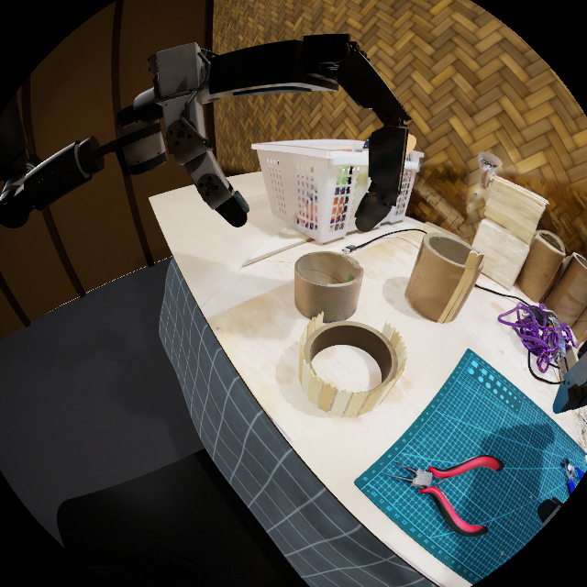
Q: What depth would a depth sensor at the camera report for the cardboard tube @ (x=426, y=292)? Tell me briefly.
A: Roughly 274 mm from the viewpoint.
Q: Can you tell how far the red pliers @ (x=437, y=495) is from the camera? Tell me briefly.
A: Estimated at 115 mm.
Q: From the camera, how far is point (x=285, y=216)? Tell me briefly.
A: Its depth is about 533 mm.
